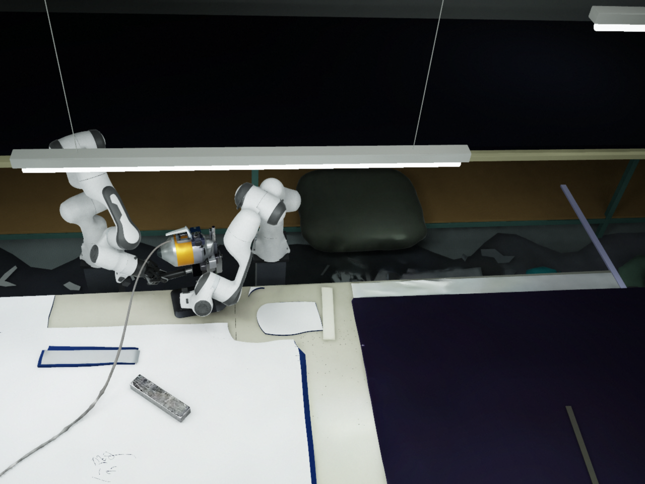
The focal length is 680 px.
**Question:** Judging by depth only, is the grey metal bar located at (x=180, y=413) nearer to the viewer than pixel (x=253, y=276)? True or false?
**Answer:** True

**Question:** Tell me if the light grey strip located at (x=99, y=356) is nearer to the camera than 5 m. True or false?
**Answer:** True

**Question:** Compare the depth of the whitish-grey flat strip located at (x=500, y=287) and the long thin strip located at (x=580, y=443); which is closer to the camera?
**Answer:** long thin strip

**Question:** How far from the camera would you say pixel (x=443, y=395) is in metres? Number only.
**Answer:** 2.80

**Question:** Of the two, pixel (x=18, y=206) and pixel (x=360, y=387), which is closest to the camera?
**Answer:** pixel (x=360, y=387)

